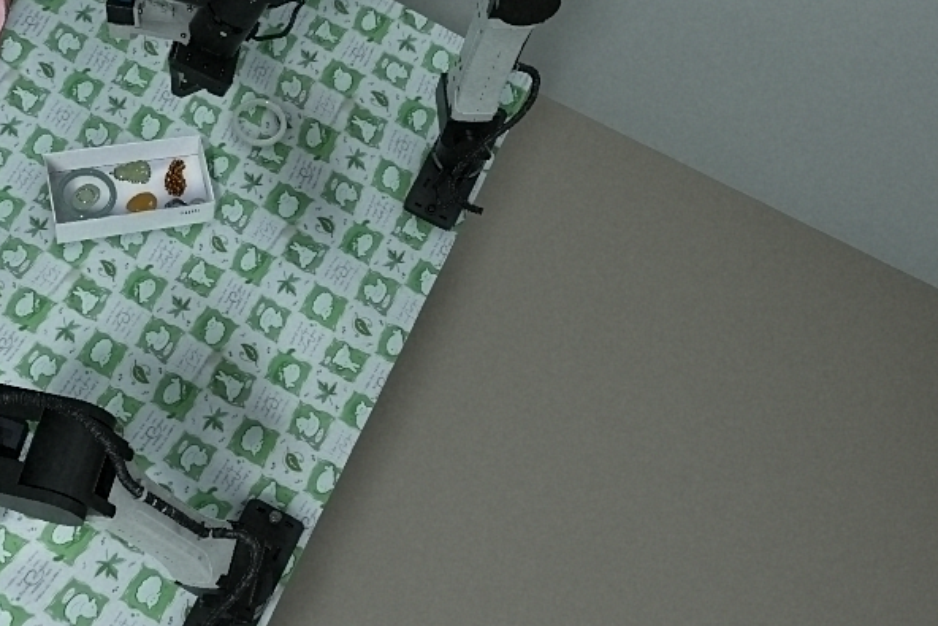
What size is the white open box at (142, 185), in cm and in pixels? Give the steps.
Actual span ≈ 19.2 cm
Edge pixels: (50, 198), (208, 176)
Apparent span = sqrt((208 - 50)^2 + (198 - 176)^2) = 160 px
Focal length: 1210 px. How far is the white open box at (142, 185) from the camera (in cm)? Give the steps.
Distance = focal length * actual span / apparent span = 1210 * 19.2 / 160 = 145.2 cm
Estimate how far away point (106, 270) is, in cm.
143.8
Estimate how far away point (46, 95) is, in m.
1.518
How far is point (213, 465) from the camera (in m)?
1.362
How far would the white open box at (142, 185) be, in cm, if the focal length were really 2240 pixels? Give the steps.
Distance = focal length * actual span / apparent span = 2240 * 19.2 / 160 = 268.8 cm
